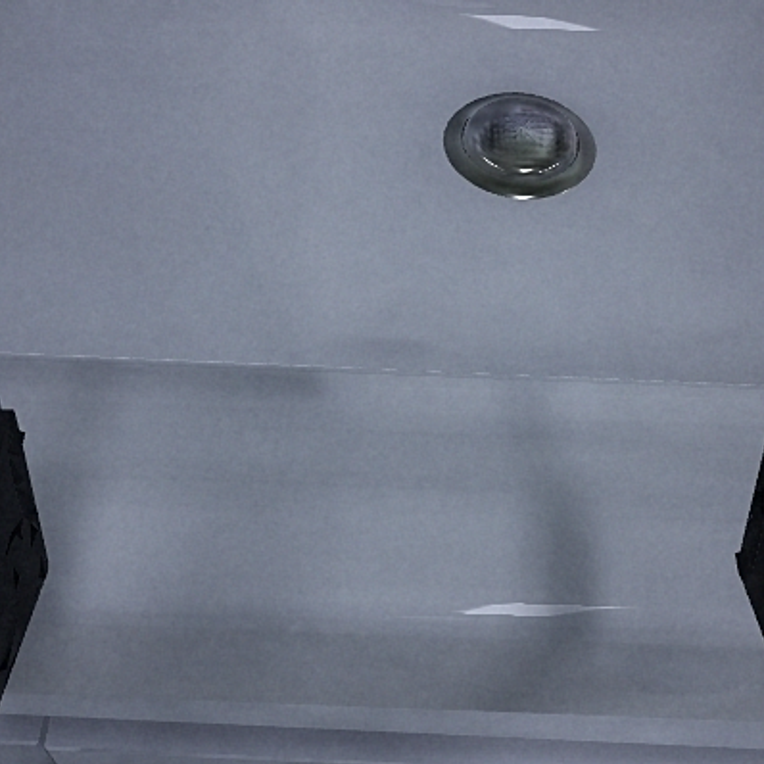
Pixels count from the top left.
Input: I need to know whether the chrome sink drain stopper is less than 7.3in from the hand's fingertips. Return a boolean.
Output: False
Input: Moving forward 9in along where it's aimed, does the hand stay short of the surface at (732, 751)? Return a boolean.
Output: False
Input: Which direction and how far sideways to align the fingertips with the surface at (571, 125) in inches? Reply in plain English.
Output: It comes to 3.2in to the right.
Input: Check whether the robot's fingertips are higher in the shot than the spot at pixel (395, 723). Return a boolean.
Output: True.
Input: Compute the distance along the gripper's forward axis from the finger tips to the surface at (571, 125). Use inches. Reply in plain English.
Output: Something like 14.5in.
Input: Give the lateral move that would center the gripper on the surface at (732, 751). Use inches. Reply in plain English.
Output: 4.5in to the right, more or less.
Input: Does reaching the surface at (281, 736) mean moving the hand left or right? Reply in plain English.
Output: Left for the surface at (281, 736).
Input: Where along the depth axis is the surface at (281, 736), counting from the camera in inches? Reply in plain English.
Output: It's about 14.6in away.
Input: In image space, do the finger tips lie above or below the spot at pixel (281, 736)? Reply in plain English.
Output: In the photo, the finger tips are above the spot at pixel (281, 736).
